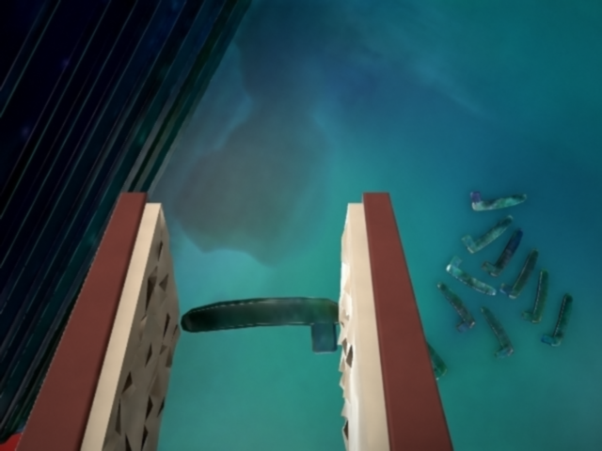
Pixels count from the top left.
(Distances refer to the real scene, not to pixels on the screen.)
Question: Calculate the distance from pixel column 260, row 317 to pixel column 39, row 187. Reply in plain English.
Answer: ~11.1 cm

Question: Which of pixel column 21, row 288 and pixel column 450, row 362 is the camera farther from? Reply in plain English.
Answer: Probably pixel column 450, row 362.

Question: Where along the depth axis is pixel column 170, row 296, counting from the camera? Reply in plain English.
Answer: The camera is 9.9 cm from pixel column 170, row 296.

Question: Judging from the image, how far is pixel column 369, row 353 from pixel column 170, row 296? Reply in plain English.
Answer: approx 3.5 cm

